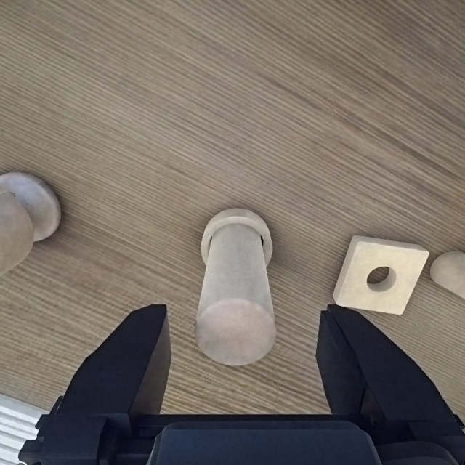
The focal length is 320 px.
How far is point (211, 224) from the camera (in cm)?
17.8
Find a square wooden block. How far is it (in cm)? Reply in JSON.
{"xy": [405, 270], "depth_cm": 19.1}
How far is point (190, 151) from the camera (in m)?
0.179
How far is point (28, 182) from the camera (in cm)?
18.0
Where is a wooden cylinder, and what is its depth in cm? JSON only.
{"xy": [251, 322], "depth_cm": 11.1}
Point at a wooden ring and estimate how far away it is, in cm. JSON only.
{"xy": [235, 215], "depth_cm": 17.7}
